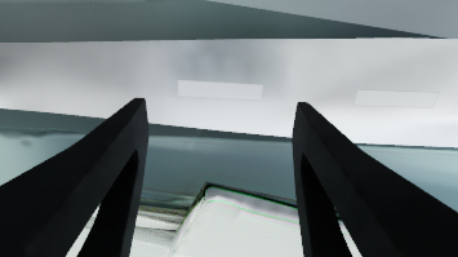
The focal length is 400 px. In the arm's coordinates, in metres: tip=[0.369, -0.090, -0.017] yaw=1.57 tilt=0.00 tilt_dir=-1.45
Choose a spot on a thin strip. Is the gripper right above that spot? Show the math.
Thin strip: pixel (417, 102)
Spot straight below the gripper: (222, 96)
Error right in the picture ≈ 0.061 m
Error up in the picture ≈ 0.000 m
Picture right, in the arm's axes = (cos(yaw), sin(yaw)) = (cos(1.57), sin(1.57)) = (0.001, 1.000)
Picture up, in the arm's axes = (-sin(yaw), cos(yaw)) = (-1.000, 0.001)
Move = error right * picture right + error up * picture up = 0.061 * (0.001, 1.000) + 0.000 * (-1.000, 0.001) = (0.000, 0.061) m
Target = tip + move = (0.369, -0.090) + (0.000, 0.061) = (0.369, -0.029) m
Length of the move = sqrt(0.000^2 + 0.061^2) = 0.061 m
Lined up (within 0.02 m)? 0.061 >= 0.02, so no
